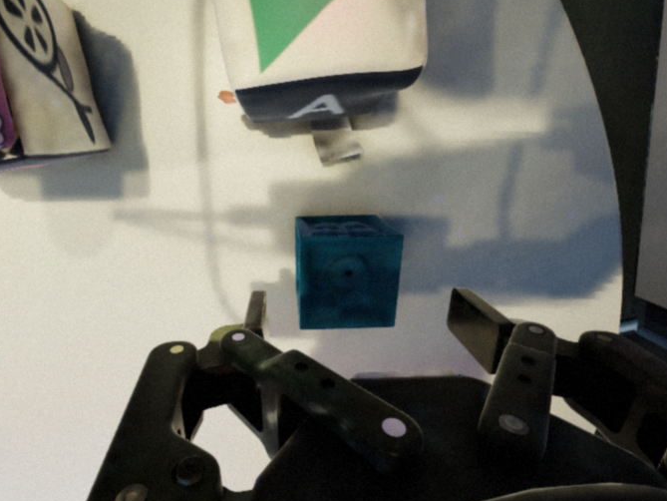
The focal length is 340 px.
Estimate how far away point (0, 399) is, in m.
0.26
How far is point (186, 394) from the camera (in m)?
0.10
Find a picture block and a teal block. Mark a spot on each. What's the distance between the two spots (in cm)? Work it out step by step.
Picture block: pixel (335, 11), depth ≈ 11.8 cm
Teal block: pixel (353, 263), depth ≈ 17.9 cm
Difference across the image ≈ 8.9 cm
Depth difference = 17.9 - 11.8 = 6.1 cm
Straight-line distance = √(difference across the image² + depth difference²) = √(8.9² + 6.1²) = 10.8 cm
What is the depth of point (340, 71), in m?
0.12
